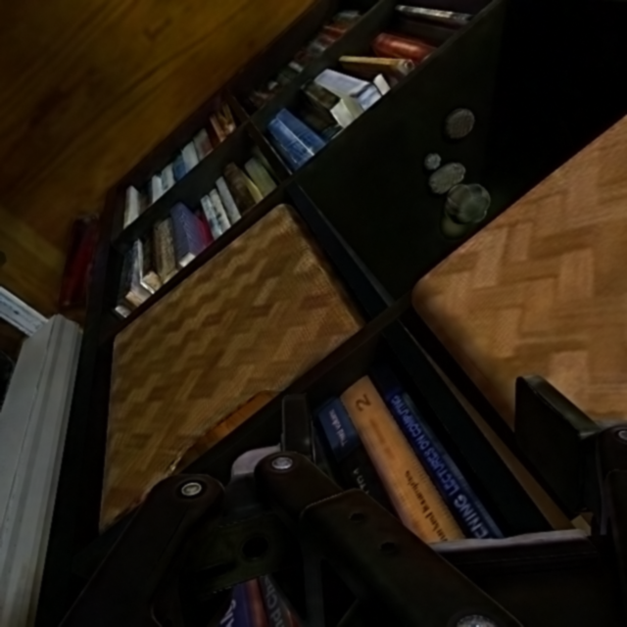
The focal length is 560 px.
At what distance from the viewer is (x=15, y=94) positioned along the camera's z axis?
4.042 feet

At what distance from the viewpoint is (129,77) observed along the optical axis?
1.272 m

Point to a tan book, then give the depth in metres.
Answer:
[381, 428], 0.401 metres

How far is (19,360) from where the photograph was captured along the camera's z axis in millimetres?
1450

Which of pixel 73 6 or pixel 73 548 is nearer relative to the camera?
pixel 73 548

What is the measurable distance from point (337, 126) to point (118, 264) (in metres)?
0.475

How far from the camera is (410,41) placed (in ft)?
2.883

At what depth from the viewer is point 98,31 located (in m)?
1.212

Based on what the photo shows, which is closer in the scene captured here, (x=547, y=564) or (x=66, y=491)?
(x=547, y=564)

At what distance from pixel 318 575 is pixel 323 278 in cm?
46.3

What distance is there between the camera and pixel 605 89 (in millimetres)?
629

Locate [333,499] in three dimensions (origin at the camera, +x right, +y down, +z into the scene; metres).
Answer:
(0.003, 0.031, 0.094)

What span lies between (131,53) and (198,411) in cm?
103.4

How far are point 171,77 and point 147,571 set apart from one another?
54.14 inches

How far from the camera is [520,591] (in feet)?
0.266

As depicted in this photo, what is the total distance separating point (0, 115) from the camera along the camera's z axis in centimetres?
124.5

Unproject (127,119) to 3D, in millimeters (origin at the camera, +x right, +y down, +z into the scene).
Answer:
(-437, -458, 1314)
